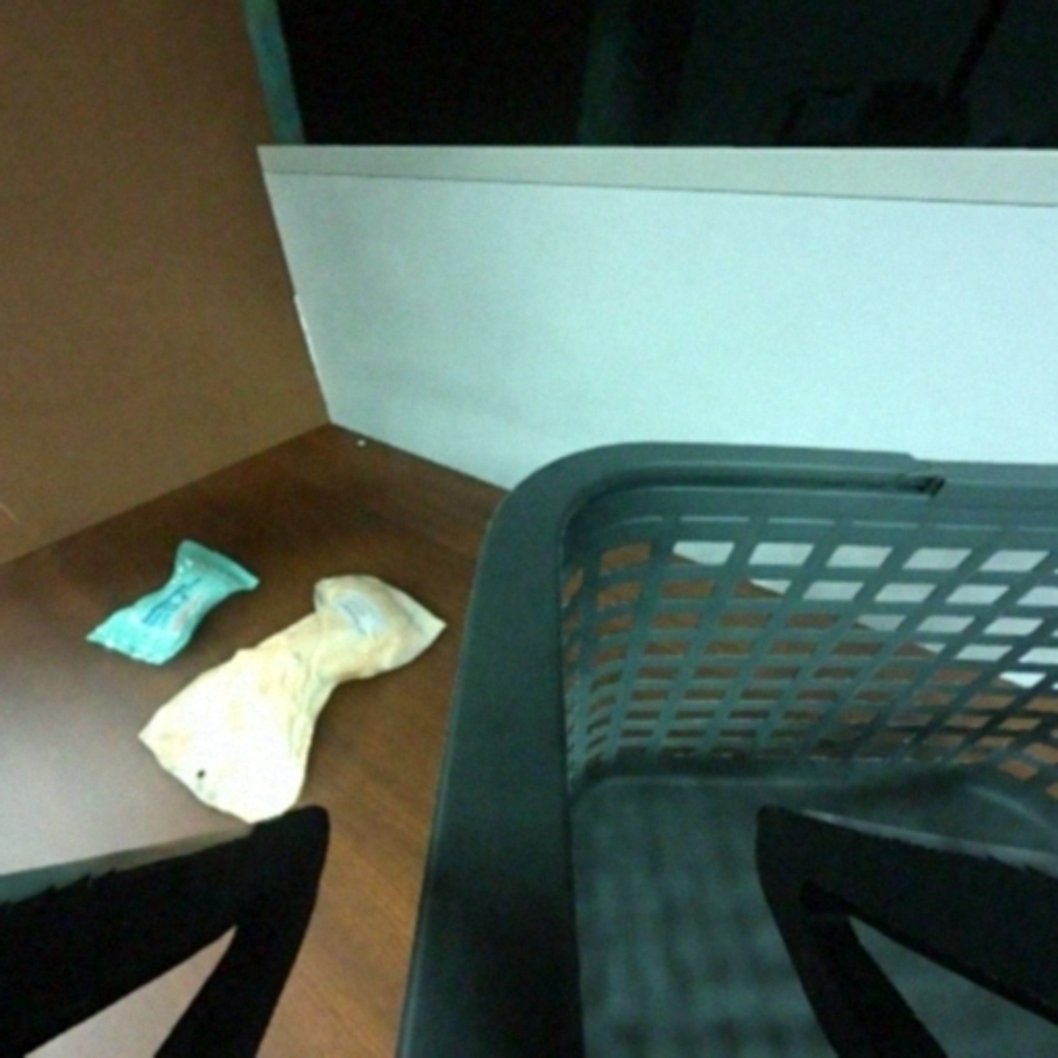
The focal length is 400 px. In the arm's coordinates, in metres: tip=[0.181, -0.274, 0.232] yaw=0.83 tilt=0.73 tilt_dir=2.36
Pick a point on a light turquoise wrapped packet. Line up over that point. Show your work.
Light turquoise wrapped packet: at (174, 623)
Going straight down, the gripper lands at: (517, 947)
Error right in the picture ≈ -0.326 m
Error up in the picture ≈ 0.205 m
Picture right, in the arm's axes = (cos(yaw), sin(yaw)) = (cos(0.83), sin(0.83)) = (0.675, 0.738)
Picture up, in the arm's axes = (-sin(yaw), cos(yaw)) = (-0.738, 0.675)
Move = error right × picture right + error up × picture up = -0.326 × (0.675, 0.738) + 0.205 × (-0.738, 0.675) = (-0.371, -0.102) m
Target = tip + move = (0.181, -0.274) + (-0.371, -0.102) = (-0.190, -0.376) m
Distance to move = √((-0.371)² + (-0.102)²) = 0.385 m
Lined up to begin with (within 0.02 m)? 0.385 ≥ 0.02, so no
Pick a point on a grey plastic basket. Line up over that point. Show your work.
Grey plastic basket: at (645, 904)
Going straight down, the gripper lands at: (517, 947)
Error right in the picture ≈ 0.078 m
Error up in the picture ≈ 0.017 m
Picture right, in the arm's axes = (cos(yaw), sin(yaw)) = (cos(0.83), sin(0.83)) = (0.675, 0.738)
Picture up, in the arm's axes = (-sin(yaw), cos(yaw)) = (-0.738, 0.675)
Move = error right × picture right + error up × picture up = 0.078 × (0.675, 0.738) + 0.017 × (-0.738, 0.675) = (0.040, 0.069) m
Target = tip + move = (0.181, -0.274) + (0.040, 0.069) = (0.221, -0.205) m
Distance to move = √(0.040² + 0.069²) = 0.080 m
Lined up to begin with (within 0.02 m)? 0.080 ≥ 0.02, so no
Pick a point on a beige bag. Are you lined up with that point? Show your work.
Beige bag: at (271, 718)
Going straight down, the gripper lands at: (517, 947)
Error right in the picture ≈ -0.192 m
Error up in the picture ≈ 0.118 m
Picture right, in the arm's axes = (cos(yaw), sin(yaw)) = (cos(0.83), sin(0.83)) = (0.675, 0.738)
Picture up, in the arm's axes = (-sin(yaw), cos(yaw)) = (-0.738, 0.675)
Move = error right × picture right + error up × picture up = -0.192 × (0.675, 0.738) + 0.118 × (-0.738, 0.675) = (-0.217, -0.062) m
Target = tip + move = (0.181, -0.274) + (-0.217, -0.062) = (-0.036, -0.336) m
Distance to move = √((-0.217)² + (-0.062)²) = 0.226 m
Lined up (within 0.02 m)? 0.226 ≥ 0.02, so no
